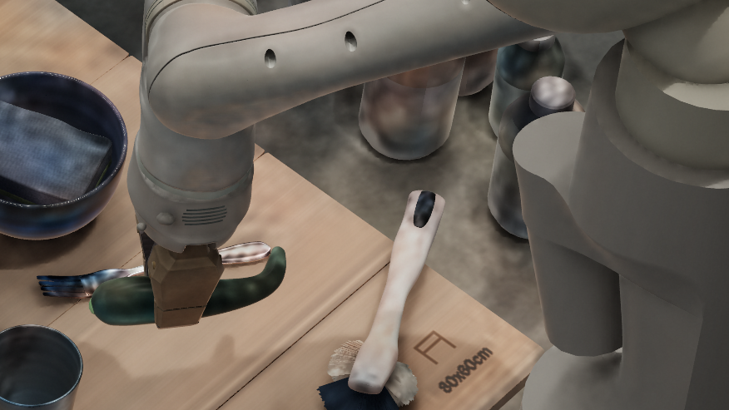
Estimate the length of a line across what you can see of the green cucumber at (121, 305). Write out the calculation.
Actual size ≈ 3.5 cm
Opposite edges: (120, 277), (122, 325)
Apparent size = √((122 − 120)² + (325 − 277)²) = 48 px
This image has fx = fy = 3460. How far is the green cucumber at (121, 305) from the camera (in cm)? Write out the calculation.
Depth = focal length × actual size ÷ apparent size = 3460 × 3.5 ÷ 48 = 252.3 cm
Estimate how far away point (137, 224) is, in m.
2.414
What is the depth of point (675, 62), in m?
1.698
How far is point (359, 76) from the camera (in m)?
2.273
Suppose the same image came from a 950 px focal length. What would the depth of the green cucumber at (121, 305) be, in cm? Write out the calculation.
Depth = focal length × actual size ÷ apparent size = 950 × 3.5 ÷ 48 = 69.3 cm
